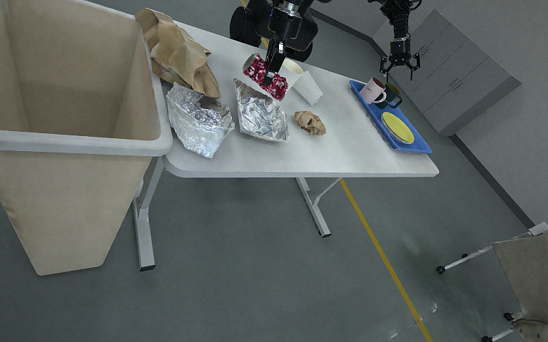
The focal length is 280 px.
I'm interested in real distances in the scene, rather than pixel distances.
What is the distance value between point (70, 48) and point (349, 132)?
0.90m

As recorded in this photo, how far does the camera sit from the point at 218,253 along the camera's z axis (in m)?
1.31

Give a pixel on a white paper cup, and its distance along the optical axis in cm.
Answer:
(314, 95), 98.0 cm

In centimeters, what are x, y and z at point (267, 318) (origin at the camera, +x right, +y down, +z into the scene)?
(-3.0, 65.7, 123.9)

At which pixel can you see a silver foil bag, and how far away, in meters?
(185, 105), 0.658 meters

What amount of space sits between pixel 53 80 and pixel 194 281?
87.5cm

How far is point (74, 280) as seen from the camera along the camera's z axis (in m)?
0.98

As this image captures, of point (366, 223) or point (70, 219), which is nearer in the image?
point (70, 219)

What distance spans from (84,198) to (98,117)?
1.407ft

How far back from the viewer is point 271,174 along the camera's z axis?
0.70 m

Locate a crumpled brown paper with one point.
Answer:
(305, 120)

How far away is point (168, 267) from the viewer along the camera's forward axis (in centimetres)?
115.9

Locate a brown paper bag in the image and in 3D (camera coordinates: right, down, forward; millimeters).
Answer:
[171,60], at (-241, -262, 655)

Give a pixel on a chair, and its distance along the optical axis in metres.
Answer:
(513,254), 1.719 metres

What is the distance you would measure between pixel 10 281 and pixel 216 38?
104.7cm

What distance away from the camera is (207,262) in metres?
1.26

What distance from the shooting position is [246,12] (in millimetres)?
1022

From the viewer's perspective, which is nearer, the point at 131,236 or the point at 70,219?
the point at 70,219

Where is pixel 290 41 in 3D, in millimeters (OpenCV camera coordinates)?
(67, -520, 1115)

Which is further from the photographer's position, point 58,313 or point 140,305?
point 140,305

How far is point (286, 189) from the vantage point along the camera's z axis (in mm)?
1809

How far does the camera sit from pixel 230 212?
147.9 cm

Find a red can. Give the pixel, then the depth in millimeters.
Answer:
(252,65), 684 millimeters
